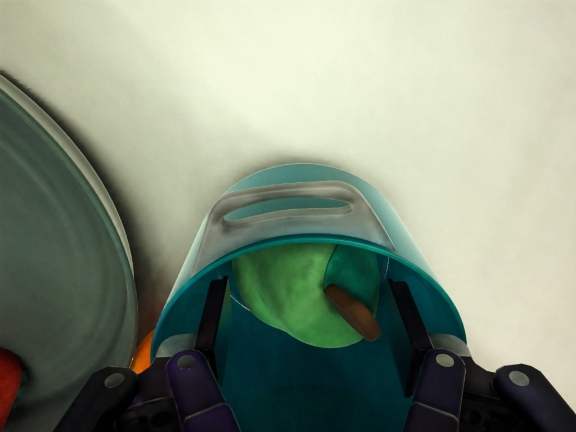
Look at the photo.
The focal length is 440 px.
Question: Which has the larger distance to the camera, point column 239, row 30 or point column 435, row 235?
Answer: point column 435, row 235

Question: Quick one: depth of point column 457, row 210 in centimetres? Round it. Digits only.
Answer: 22

Question: Point column 304, row 10 is how far from point column 342, row 90 in centimetres? Round it. Digits only.
Answer: 4

Question: How far is point column 304, row 10 from where the picture was taken in centimetres? Round it. Digits only.
Answer: 18

Question: Compute the depth of point column 241, row 100 in camera coordinates. Answer in centimetres. Round it. Digits only.
Answer: 19

Question: What's the distance to point column 342, row 90 from the camera position in centimetres? Round it. Digits only.
Answer: 19

Question: Could you tell me how far apart point column 239, row 30 and point column 241, row 100 really are in centimetres? Round it. Digits only.
Answer: 3

